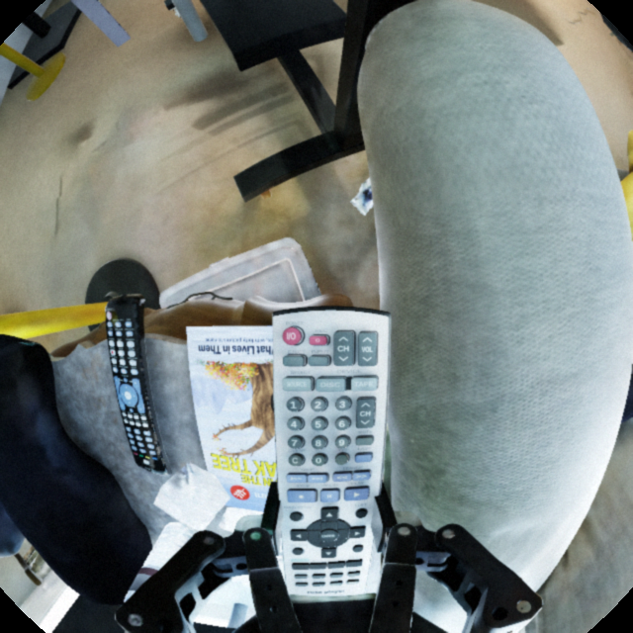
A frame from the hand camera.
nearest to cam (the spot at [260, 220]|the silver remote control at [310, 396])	The silver remote control at [310, 396]
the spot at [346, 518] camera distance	0.119 m
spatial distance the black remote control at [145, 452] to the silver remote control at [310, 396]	0.261 m
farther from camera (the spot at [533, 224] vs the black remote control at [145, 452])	The black remote control at [145, 452]
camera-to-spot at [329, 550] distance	0.117 m
